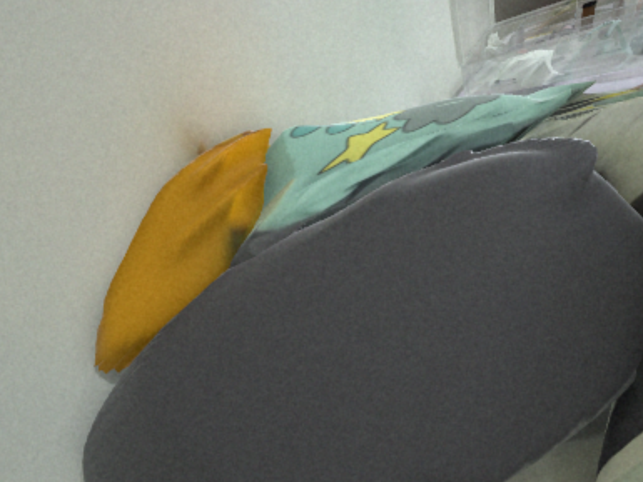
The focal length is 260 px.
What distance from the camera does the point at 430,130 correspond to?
0.162 m

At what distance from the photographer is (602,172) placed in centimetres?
11.0

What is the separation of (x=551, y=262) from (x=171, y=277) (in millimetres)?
190

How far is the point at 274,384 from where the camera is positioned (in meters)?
0.103

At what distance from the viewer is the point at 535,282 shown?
79mm

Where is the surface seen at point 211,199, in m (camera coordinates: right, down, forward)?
(-0.073, -0.029, 0.180)

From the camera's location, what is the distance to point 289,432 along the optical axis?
94 millimetres

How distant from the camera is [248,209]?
19.2cm

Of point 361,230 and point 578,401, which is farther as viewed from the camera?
point 361,230

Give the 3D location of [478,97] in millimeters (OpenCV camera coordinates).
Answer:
(113, -104, 171)

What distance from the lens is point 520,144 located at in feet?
0.372

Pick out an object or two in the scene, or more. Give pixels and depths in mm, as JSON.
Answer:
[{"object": "mustard orange cloth", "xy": [222, 215], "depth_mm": 179}]

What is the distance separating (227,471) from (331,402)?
0.046 meters

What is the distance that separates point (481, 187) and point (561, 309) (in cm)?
4.8

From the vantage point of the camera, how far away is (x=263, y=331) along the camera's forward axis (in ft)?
0.378

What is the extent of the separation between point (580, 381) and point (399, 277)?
2.33 inches

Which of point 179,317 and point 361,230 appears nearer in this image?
point 361,230

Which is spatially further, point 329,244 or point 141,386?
point 141,386
